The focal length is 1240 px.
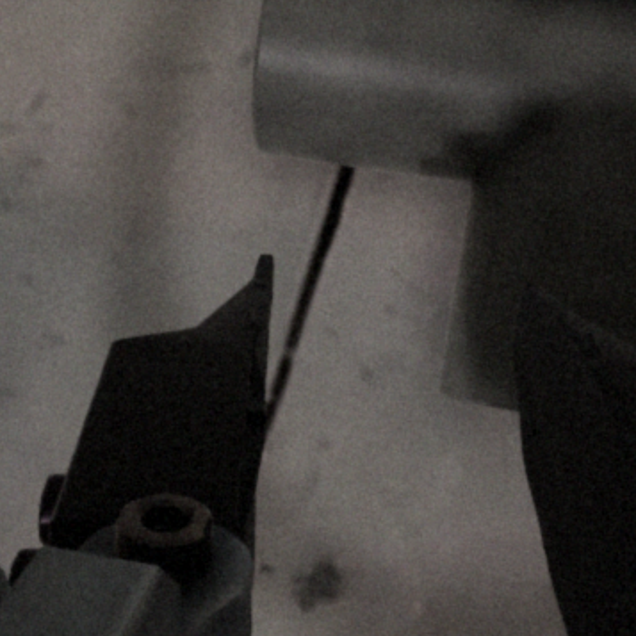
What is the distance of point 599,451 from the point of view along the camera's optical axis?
0.302 ft

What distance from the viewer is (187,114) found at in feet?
0.671

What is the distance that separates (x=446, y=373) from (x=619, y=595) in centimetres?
9.5

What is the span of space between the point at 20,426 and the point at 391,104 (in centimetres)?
8.4

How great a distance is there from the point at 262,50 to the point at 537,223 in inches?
1.77

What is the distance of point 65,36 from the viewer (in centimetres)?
20.7

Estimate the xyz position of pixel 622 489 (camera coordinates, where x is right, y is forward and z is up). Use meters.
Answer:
(0.021, 0.085, -0.012)

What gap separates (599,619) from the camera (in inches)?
3.50

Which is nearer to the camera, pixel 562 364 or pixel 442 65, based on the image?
pixel 562 364

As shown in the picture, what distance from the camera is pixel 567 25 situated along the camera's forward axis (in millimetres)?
168

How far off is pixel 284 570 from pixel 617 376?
11.4 centimetres

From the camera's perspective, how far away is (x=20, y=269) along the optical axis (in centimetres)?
20.6

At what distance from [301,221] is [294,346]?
2.0 cm

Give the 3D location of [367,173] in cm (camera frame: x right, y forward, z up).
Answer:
(0.8, 20.2, 2.4)

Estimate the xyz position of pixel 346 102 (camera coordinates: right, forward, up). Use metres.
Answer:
(0.004, 0.173, 0.030)

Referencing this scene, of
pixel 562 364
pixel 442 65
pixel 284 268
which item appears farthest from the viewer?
pixel 284 268

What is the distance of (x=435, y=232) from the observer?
0.200 metres

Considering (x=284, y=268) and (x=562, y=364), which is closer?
(x=562, y=364)

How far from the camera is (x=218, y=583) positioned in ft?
0.222

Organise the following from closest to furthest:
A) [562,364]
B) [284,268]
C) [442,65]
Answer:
[562,364], [442,65], [284,268]

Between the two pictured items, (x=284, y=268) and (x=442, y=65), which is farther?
(x=284, y=268)

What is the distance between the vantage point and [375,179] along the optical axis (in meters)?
0.201
